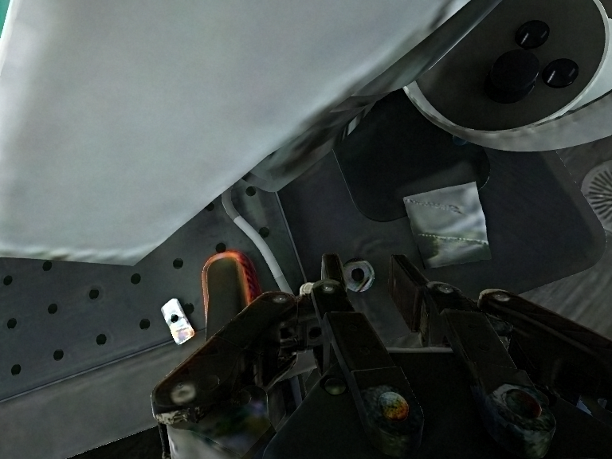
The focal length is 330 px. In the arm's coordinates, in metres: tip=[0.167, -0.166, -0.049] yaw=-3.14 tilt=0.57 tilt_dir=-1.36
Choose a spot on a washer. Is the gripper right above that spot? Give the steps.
Washer: pixel (368, 268)
Where the gripper would land: (362, 274)
Offset right in the image ≈ 0.004 m
Offset up in the image ≈ 0.002 m
Image right, in the arm's axes = (cos(yaw), sin(yaw)) = (cos(-3.14), sin(-3.14)) = (-1.000, -0.002)
Image up, in the arm's axes = (-sin(yaw), cos(yaw)) = (0.002, -1.000)
Move = offset right × image right + offset up × image up = 0.004 × (-1.000, -0.002) + 0.002 × (0.002, -1.000) = (-0.004, -0.002) m
Goal = tip + move = (0.167, -0.166) + (-0.004, -0.002) = (0.163, -0.168) m
Distance to move = √((-0.004)² + (-0.002)²) = 0.004 m
Lined up (within 0.02 m)? 0.004 < 0.02, so yes
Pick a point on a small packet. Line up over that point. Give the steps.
Small packet: pixel (441, 217)
Where the gripper would land: (362, 274)
Offset right in the image ≈ 0.045 m
Offset up in the image ≈ 0.031 m
Image right, in the arm's axes = (cos(yaw), sin(yaw)) = (cos(-3.14), sin(-3.14)) = (-1.000, -0.002)
Image up, in the arm's axes = (-sin(yaw), cos(yaw)) = (0.002, -1.000)
Move = offset right × image right + offset up × image up = 0.045 × (-1.000, -0.002) + 0.031 × (0.002, -1.000) = (-0.045, -0.031) m
Goal = tip + move = (0.167, -0.166) + (-0.045, -0.031) = (0.122, -0.197) m
Distance to move = √((-0.045)² + (-0.031)²) = 0.055 m
Already lined up (within 0.02 m)? 0.055 ≥ 0.02, so no
